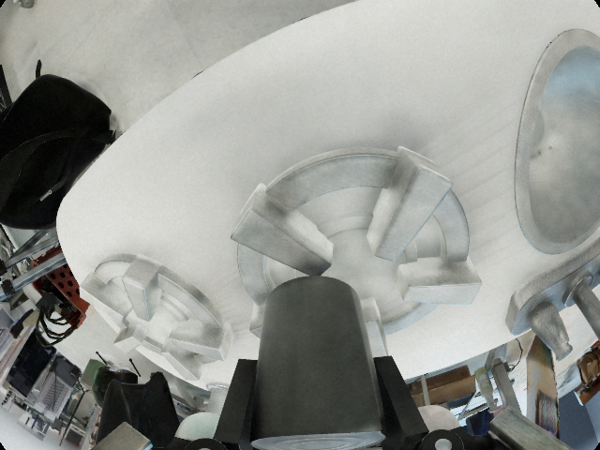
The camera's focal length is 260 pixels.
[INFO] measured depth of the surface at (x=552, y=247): 4.8 inches
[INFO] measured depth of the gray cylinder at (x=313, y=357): 2.7 inches
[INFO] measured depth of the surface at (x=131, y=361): 49.7 inches
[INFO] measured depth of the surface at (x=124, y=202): 5.1 inches
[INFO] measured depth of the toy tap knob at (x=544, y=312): 4.9 inches
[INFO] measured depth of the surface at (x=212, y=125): 4.2 inches
